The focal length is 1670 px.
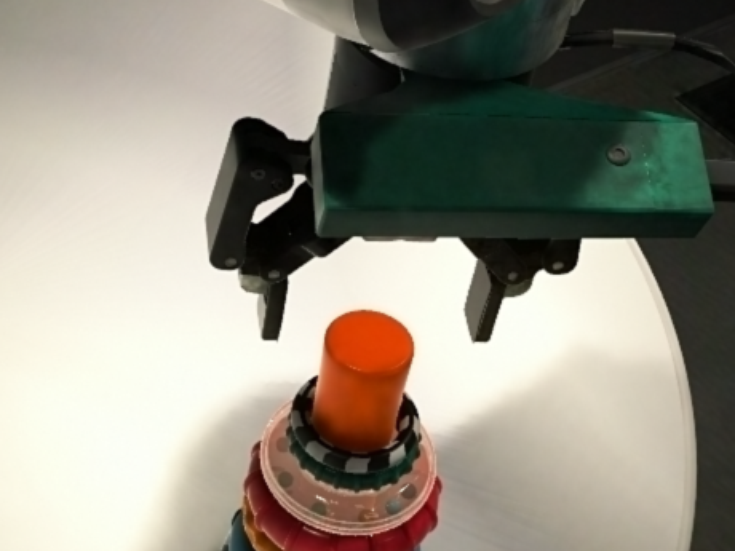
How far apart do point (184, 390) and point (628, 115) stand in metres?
0.452

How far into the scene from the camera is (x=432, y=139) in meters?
0.545

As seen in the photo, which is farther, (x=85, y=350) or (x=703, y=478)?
(x=703, y=478)

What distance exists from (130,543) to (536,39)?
0.418 m

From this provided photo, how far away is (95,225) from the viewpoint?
1.045 metres

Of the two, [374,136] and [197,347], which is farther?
[197,347]

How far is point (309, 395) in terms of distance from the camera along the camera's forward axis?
2.543ft

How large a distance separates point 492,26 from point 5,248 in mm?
536

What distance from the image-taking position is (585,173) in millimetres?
553

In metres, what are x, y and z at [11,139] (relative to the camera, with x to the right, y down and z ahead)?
(-0.235, -0.090, 1.093)

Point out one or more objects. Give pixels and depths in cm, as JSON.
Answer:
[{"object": "translucent pink ring", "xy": [280, 471], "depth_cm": 77.0}]

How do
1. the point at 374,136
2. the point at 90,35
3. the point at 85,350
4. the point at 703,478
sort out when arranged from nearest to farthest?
1. the point at 374,136
2. the point at 85,350
3. the point at 90,35
4. the point at 703,478

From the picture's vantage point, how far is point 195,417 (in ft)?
3.100

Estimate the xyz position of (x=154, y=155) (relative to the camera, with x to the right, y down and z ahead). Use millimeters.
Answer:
(-142, -80, 1102)

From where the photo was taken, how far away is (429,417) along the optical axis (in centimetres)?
97.1

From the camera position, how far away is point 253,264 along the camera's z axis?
67.5cm

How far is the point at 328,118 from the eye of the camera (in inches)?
21.31

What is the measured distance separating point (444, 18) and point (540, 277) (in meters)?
0.621
